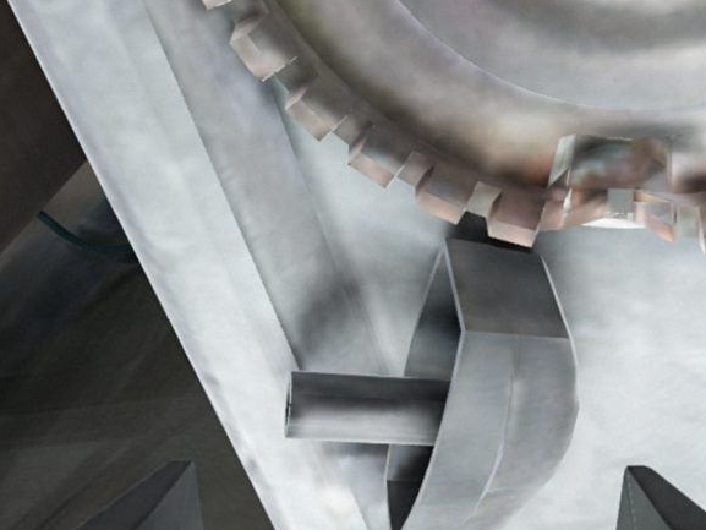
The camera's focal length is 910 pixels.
From the camera, how far is the grey knob at pixel (472, 476)? [centimeters]
It's roughly 11.9 cm from the lens.
What distance is the point at (535, 432) from the camera at? [centimeters]
Estimated at 11.8 cm.
depth of the point at (98, 98)
[centimeters]
About 10.9 cm from the camera.
Camera distance of the point at (55, 216)? [centimeters]
86.5 cm, roughly.
Depth to the point at (453, 208), please. [centimeters]
I'd estimate 9.7 cm.
